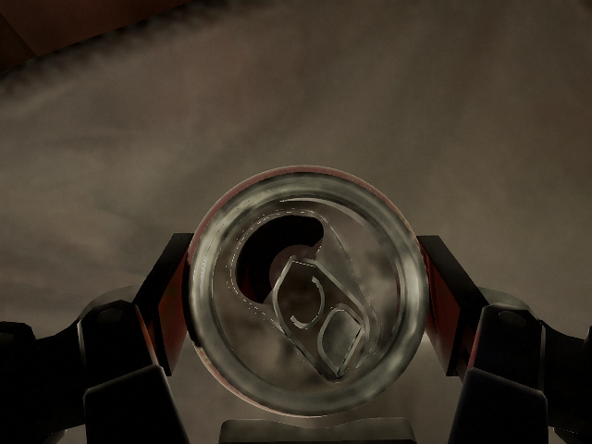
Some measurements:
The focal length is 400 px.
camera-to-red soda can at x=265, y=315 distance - 91 millimeters
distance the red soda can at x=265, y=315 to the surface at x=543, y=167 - 213 millimeters
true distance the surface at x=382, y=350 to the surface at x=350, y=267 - 20 millimeters
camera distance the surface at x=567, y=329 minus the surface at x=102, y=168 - 37 millimeters
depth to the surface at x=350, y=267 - 92 millimeters
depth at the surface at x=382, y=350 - 90 millimeters
